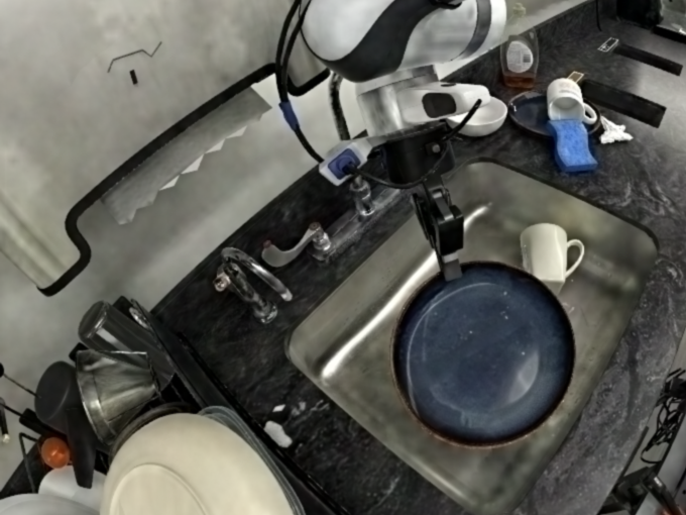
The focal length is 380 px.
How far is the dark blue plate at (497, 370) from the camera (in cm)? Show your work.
Physical size ≈ 22.1 cm
Opposite edges: (482, 260), (482, 449)
Size in the image = 449 - 260 = 189 px
Distance = focal length × physical size / size in the image = 380 × 22.1 / 189 = 44.4 cm
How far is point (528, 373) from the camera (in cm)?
42.5
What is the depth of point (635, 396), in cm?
40.3
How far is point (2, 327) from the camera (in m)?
0.310
